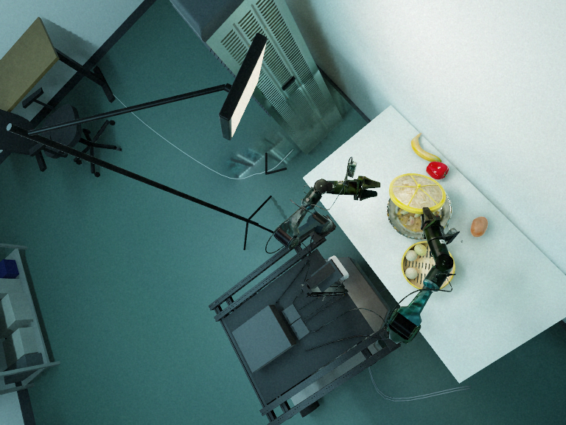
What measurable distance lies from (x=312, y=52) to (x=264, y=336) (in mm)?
2074

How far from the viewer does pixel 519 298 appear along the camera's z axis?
1.40 meters

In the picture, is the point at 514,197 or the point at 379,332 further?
the point at 379,332

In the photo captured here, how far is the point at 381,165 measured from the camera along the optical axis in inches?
68.14

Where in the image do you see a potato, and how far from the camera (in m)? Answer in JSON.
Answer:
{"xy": [482, 223], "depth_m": 1.452}

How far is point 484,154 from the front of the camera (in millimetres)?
1228

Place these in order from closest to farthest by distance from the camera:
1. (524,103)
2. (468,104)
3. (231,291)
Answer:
1. (524,103)
2. (468,104)
3. (231,291)

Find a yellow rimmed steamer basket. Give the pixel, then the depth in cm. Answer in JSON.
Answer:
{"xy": [427, 261], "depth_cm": 153.2}

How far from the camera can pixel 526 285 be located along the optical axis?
1.40m

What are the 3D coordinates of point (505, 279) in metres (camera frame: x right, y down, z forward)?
(0.935, 0.281, 1.429)

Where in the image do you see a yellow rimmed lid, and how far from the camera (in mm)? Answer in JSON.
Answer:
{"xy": [408, 196], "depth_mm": 1342}

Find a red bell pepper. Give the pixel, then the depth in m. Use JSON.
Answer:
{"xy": [436, 167], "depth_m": 1.566}

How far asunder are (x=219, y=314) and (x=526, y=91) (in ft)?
5.47

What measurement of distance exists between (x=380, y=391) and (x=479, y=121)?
1.81 metres

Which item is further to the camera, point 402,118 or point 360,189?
point 402,118

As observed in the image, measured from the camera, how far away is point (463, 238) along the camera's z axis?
4.985ft

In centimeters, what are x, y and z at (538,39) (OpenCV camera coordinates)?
(49.3, -33.4, 65.6)

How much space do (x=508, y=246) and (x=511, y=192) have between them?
0.31m

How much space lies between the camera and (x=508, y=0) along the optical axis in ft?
2.14

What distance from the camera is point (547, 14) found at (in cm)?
60.1

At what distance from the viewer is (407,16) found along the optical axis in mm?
1019
